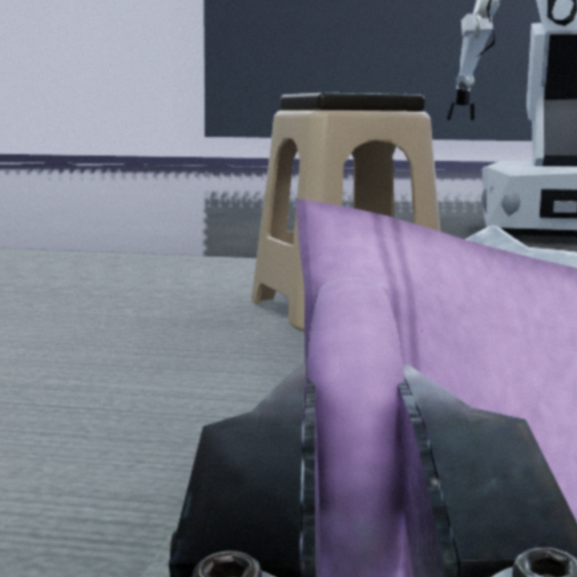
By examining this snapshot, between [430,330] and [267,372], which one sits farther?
[267,372]

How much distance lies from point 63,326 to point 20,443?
0.692 meters

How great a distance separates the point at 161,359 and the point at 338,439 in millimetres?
1553

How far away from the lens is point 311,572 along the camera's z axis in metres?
0.078

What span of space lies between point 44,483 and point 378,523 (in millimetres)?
1042

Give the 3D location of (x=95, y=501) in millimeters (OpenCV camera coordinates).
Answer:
(-217, 240, 1043)

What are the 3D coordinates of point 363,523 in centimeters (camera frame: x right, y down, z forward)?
(0.9, 2.9, 11.6)

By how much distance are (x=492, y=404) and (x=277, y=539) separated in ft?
0.293

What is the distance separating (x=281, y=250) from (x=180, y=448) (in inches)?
31.67

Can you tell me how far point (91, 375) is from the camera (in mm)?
1543

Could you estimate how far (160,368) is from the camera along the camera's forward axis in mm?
1587

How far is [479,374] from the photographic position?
16.3 cm

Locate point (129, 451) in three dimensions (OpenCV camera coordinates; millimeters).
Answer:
(-206, 211, 1199)

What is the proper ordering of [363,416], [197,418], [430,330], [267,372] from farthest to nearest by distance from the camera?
[267,372] > [197,418] > [430,330] > [363,416]

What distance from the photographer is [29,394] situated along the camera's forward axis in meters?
1.438

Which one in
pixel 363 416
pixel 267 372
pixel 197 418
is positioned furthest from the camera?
pixel 267 372

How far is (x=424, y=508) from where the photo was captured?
0.092m

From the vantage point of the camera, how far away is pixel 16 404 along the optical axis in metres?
1.385

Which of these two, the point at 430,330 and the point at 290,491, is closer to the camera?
the point at 290,491

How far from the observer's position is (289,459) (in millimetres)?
95

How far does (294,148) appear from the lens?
208.5cm

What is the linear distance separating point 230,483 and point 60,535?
931 mm
